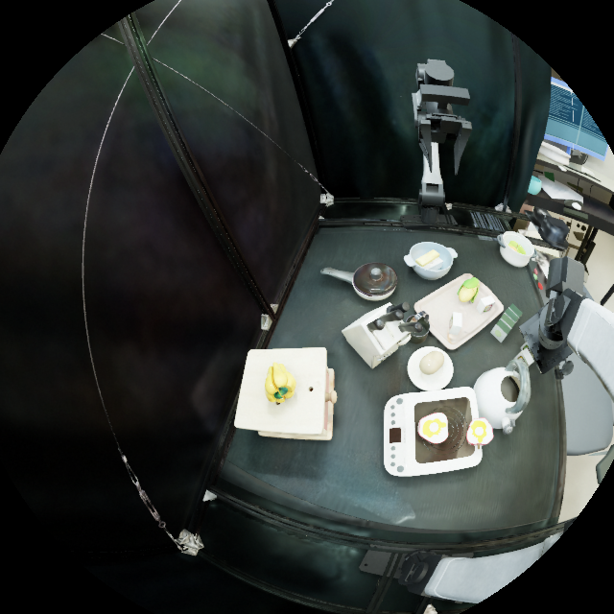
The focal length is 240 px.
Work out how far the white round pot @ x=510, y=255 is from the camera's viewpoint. Roughly 19.8 in
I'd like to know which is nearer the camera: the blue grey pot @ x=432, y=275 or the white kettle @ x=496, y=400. The white kettle
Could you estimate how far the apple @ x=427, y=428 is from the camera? Roughly 12.4 in
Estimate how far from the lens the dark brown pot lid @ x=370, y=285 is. Roughly 21.6 in
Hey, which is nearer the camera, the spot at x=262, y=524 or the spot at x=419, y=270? The spot at x=262, y=524
